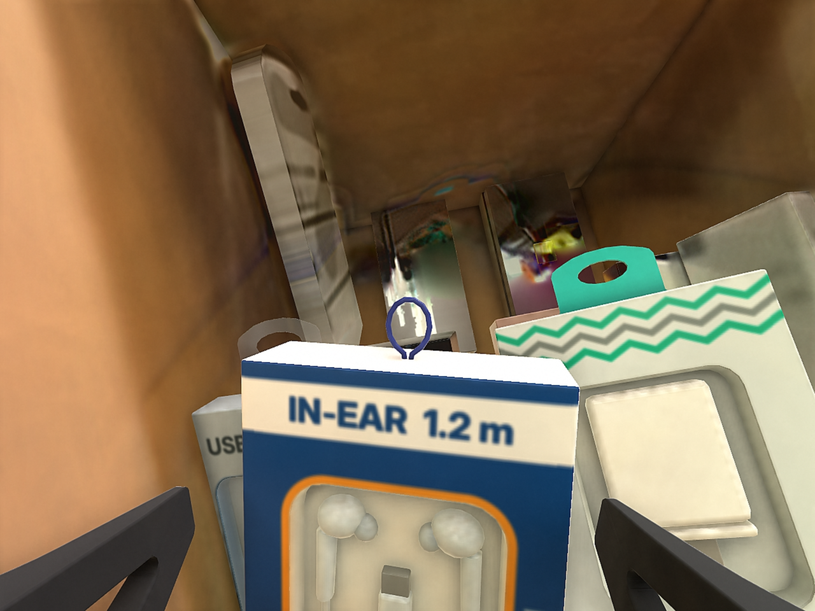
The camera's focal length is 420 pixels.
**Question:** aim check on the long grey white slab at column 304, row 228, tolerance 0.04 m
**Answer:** no

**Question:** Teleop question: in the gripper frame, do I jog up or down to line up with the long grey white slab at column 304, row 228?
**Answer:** Shift up.

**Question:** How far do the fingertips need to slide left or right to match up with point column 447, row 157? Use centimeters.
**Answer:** About 3.8 cm right, I think.

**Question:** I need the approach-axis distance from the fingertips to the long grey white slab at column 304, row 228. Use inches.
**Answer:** Something like 5.2 in.

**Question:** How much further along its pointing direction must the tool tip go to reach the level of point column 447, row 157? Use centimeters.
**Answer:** 34.6 cm along the approach axis.

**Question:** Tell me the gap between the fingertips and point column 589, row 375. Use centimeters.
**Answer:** Approximately 8.7 cm.

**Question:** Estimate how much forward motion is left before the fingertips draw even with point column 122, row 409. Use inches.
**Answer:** Roughly 0.9 in ahead of the tips.

